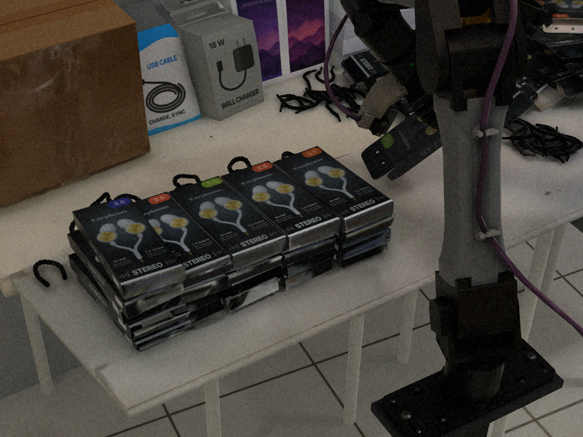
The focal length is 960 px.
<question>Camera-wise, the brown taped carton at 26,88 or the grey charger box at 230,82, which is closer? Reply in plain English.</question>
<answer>The brown taped carton.</answer>
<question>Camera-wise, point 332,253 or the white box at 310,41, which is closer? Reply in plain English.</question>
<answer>Point 332,253.</answer>
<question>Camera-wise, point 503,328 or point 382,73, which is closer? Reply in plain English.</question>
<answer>Point 503,328.</answer>
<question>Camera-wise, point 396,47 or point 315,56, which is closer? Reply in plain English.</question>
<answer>Point 396,47.</answer>
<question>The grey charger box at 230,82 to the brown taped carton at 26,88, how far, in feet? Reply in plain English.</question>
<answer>Estimated: 1.2 ft.</answer>
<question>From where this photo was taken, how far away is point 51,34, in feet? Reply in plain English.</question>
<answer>Its depth is about 4.1 ft.</answer>
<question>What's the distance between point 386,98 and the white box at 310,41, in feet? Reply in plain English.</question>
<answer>Best guess: 1.3 ft.</answer>
